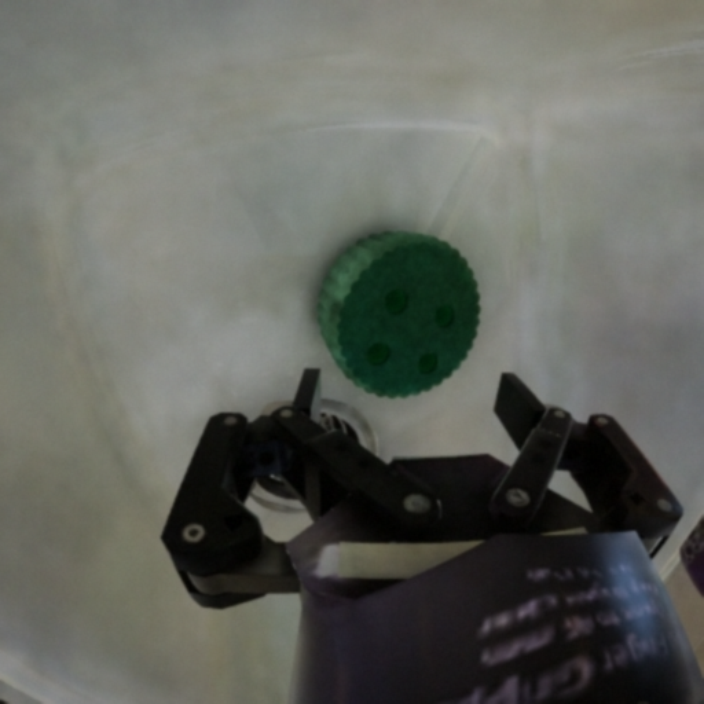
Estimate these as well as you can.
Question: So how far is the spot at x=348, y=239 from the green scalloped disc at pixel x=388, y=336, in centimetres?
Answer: 6.5

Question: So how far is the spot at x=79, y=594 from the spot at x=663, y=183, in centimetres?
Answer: 37.3

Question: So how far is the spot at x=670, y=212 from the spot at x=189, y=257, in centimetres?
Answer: 28.2

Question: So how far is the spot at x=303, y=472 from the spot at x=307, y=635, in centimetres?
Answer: 7.4

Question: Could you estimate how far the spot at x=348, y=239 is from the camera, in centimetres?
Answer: 20.6

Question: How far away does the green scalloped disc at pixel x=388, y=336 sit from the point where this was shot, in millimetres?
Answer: 193

